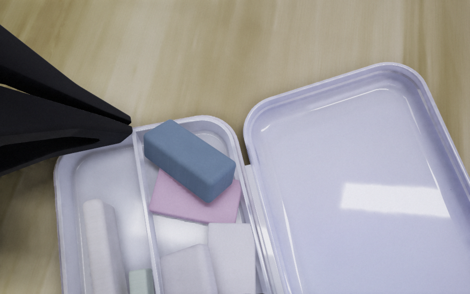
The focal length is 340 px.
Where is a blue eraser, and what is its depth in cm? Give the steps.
Location: (191, 155)
Edges: (150, 129), (227, 187)
Span in pixels = sqrt((227 - 150)^2 + (187 - 129)^2) = 96 px
Real span: about 4.6 cm
Distance = focal length * real span / span in pixels = 340 * 4.6 / 96 = 16.3 cm
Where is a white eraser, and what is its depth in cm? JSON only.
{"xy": [109, 257], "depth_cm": 14.2}
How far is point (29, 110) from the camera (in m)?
0.116
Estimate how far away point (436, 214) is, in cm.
15.6
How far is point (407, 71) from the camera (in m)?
0.167
